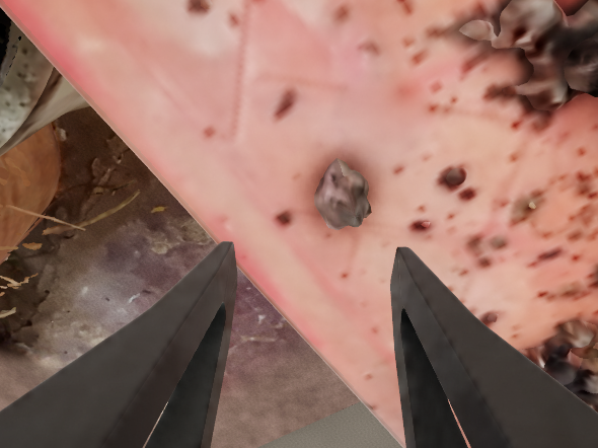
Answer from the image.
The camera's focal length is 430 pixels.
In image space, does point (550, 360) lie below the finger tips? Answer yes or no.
Yes.
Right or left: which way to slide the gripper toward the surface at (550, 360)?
Pretty sure it's right.
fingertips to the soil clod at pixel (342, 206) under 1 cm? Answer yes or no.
No.
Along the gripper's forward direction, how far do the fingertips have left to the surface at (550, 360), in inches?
The surface at (550, 360) is 1.0 in ahead.
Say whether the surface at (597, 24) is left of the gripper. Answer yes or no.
No.
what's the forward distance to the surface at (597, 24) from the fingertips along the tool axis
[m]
Around 0.047 m to go.
